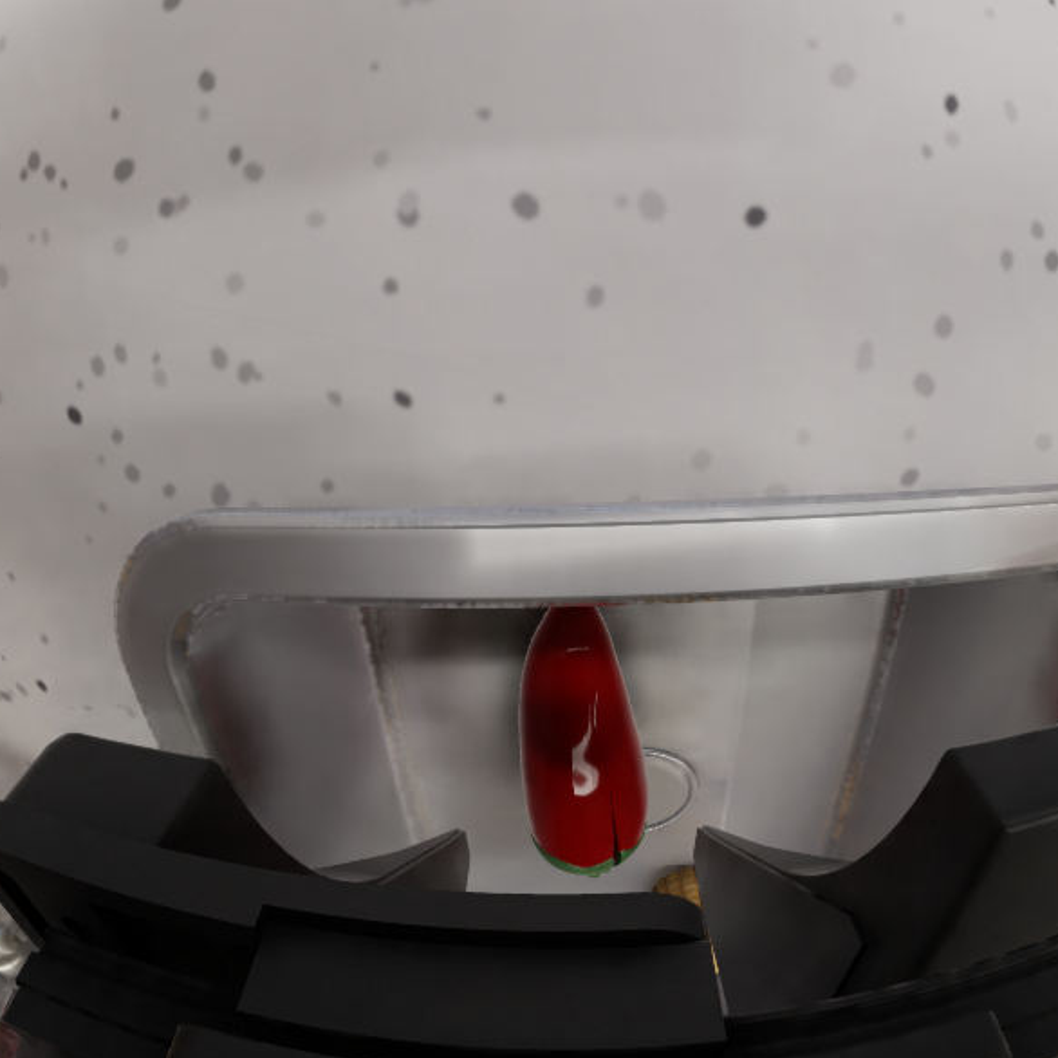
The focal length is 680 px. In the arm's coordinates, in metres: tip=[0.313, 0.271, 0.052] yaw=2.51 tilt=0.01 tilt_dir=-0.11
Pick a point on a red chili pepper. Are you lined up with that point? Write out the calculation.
Red chili pepper: at (573, 676)
Spot straight below the gripper: (581, 830)
Gap right in the image: about -0.002 m
Gap up in the image: about 0.041 m
Image right, in the arm's axes = (cos(yaw), sin(yaw)) = (cos(2.51), sin(2.51)) = (-0.807, 0.590)
Image up, in the arm's axes = (-sin(yaw), cos(yaw)) = (-0.590, -0.807)
Move = gap right * image right + gap up * image up = -0.002 * (-0.807, 0.590) + 0.041 * (-0.590, -0.807) = (-0.023, -0.034) m
Goal = tip + move = (0.313, 0.271) + (-0.023, -0.034) = (0.290, 0.237) m
Distance to move = sqrt((-0.023)^2 + (-0.034)^2) = 0.041 m
Lined up (within 0.02 m)? 0.041 >= 0.02, so no
